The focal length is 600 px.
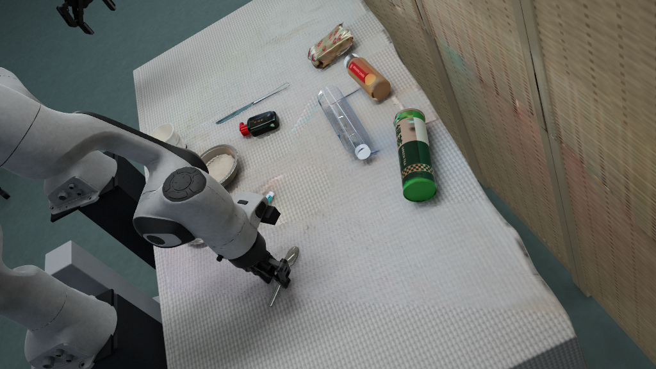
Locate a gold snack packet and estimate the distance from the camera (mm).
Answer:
(336, 39), 1534 mm

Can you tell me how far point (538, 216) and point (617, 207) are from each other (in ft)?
1.795

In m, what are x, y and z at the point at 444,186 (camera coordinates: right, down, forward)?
(0.230, 0.004, 1.180)

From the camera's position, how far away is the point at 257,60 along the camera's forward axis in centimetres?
169.2

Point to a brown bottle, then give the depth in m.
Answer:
(365, 71), 1.395 m

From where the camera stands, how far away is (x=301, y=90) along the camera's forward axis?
5.035 feet

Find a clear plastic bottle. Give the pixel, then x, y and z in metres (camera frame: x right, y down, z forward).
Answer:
(338, 113), at (0.024, -0.159, 1.339)

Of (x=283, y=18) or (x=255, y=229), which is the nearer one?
(x=255, y=229)

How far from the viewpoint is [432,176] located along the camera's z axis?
115.1 cm

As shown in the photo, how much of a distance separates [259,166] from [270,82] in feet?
0.957

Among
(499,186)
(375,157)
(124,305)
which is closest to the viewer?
(375,157)

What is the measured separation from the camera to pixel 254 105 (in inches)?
62.15

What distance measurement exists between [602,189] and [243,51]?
41.83 inches

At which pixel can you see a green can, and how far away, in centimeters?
(409, 125), 122.1 centimeters

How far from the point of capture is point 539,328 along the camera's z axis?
0.946 meters

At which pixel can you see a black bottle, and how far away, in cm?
(266, 122), 146.4 cm

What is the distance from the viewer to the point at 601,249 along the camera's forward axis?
133.8 centimetres

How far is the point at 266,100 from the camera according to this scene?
157.0cm

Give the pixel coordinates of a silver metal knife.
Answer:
[235, 113]

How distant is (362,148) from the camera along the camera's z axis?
1267mm

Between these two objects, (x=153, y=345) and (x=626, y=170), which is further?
(x=153, y=345)

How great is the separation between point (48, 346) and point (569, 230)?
120.9 centimetres

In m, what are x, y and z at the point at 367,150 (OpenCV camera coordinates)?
(0.084, -0.072, 1.274)
